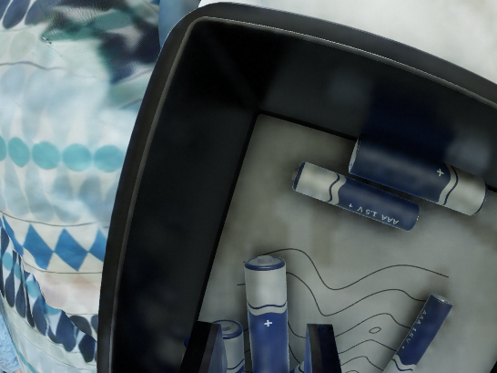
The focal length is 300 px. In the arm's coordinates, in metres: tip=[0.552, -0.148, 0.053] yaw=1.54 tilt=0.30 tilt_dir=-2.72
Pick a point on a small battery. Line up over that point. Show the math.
Small battery: pixel (330, 192)
Going straight down, the gripper lands at: (272, 324)
Offset right in the image ≈ 0.019 m
Offset up in the image ≈ 0.045 m
Image right, in the arm's axes = (cos(yaw), sin(yaw)) = (cos(1.54), sin(1.54)) = (0.031, 1.000)
Image up, in the arm's axes = (-sin(yaw), cos(yaw)) = (-1.000, 0.031)
Move = offset right · image right + offset up · image up = 0.019 · (0.031, 1.000) + 0.045 · (-1.000, 0.031) = (-0.044, 0.020) m
New position = tip + move = (0.552, -0.148) + (-0.044, 0.020) = (0.508, -0.128) m
Distance to move = √((-0.044)² + 0.020²) = 0.048 m
Lined up before moving (within 0.02 m)? 0.048 ≥ 0.02, so no
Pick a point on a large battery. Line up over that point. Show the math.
Large battery: pixel (268, 307)
Going straight down, the gripper lands at: (272, 324)
Offset right in the image ≈ 0.000 m
Offset up in the image ≈ 0.007 m
Image right, in the arm's axes = (cos(yaw), sin(yaw)) = (cos(1.54), sin(1.54)) = (0.031, 1.000)
Image up, in the arm's axes = (-sin(yaw), cos(yaw)) = (-1.000, 0.031)
Move = offset right · image right + offset up · image up = 0.000 · (0.031, 1.000) + 0.007 · (-1.000, 0.031) = (-0.007, 0.000) m
New position = tip + move = (0.552, -0.148) + (-0.007, 0.000) = (0.545, -0.148) m
Distance to move = √((-0.007)² + 0.000²) = 0.007 m
Lined up before moving (within 0.02 m)? 0.007 < 0.02, so yes
